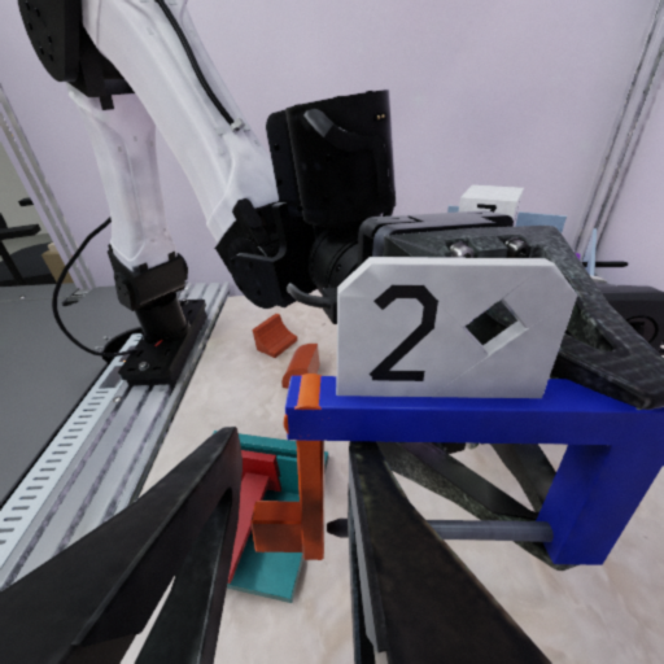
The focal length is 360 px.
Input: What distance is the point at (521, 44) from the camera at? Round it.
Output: I'd say 55 centimetres.
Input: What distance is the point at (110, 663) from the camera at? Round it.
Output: I'd say 4 centimetres.
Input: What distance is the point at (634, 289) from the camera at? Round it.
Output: I'd say 16 centimetres.
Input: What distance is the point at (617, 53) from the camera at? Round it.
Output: I'd say 56 centimetres.
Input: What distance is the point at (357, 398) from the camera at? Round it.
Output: I'd say 8 centimetres.
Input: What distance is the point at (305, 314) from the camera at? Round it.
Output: I'd say 65 centimetres.
